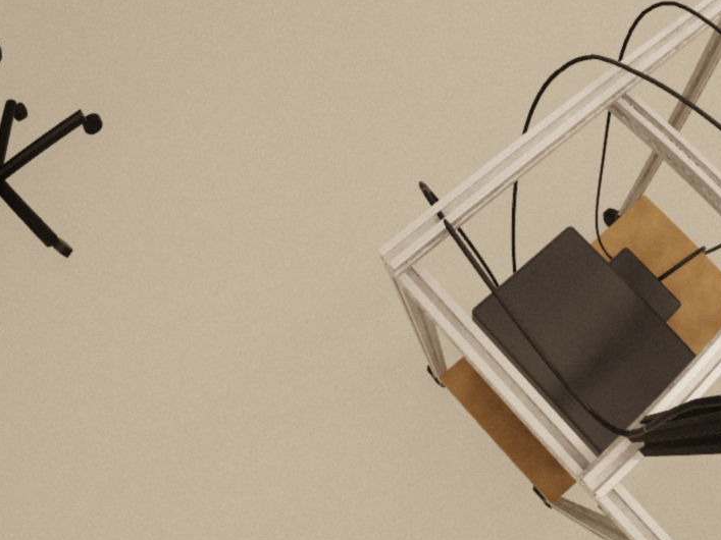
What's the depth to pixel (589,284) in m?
0.59 m

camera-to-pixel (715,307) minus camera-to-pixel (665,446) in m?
0.56 m

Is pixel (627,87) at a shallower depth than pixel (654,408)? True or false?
false

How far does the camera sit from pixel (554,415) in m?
0.35 m

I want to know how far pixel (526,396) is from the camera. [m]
0.37 m

